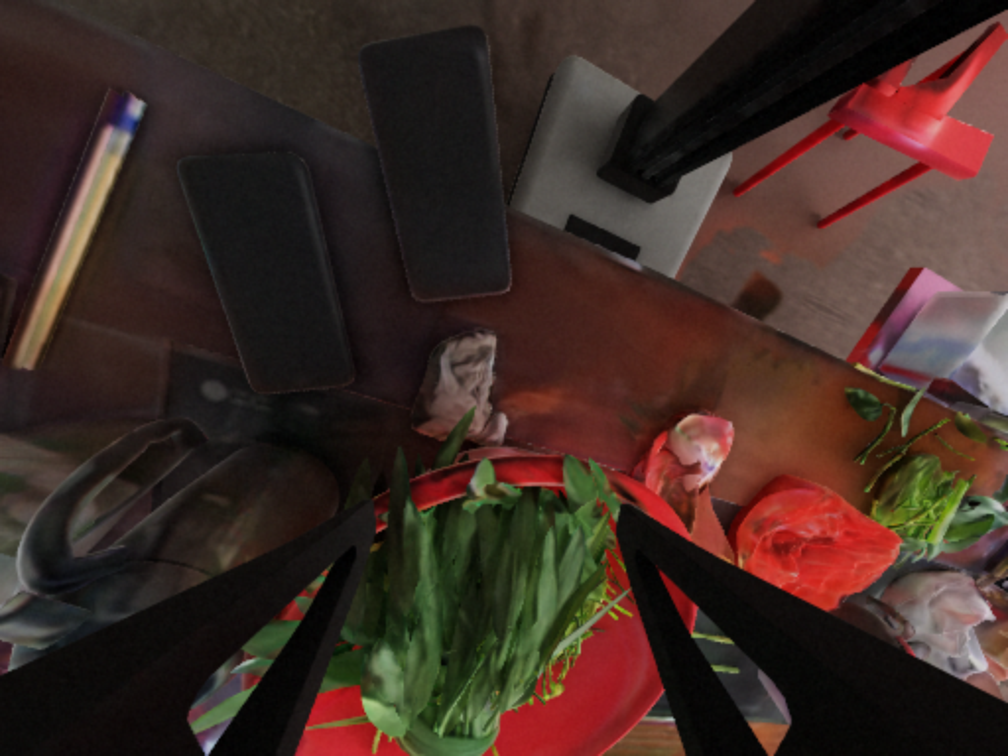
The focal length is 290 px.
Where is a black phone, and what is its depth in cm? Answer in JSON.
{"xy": [457, 180], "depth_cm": 21.0}
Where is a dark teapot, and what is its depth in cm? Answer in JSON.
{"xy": [256, 522], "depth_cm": 20.1}
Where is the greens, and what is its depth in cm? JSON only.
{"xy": [571, 506], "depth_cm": 17.4}
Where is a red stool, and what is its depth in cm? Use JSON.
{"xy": [918, 119], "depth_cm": 53.4}
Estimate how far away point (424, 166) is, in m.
0.205
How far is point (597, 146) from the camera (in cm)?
65.5
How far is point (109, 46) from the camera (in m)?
0.178
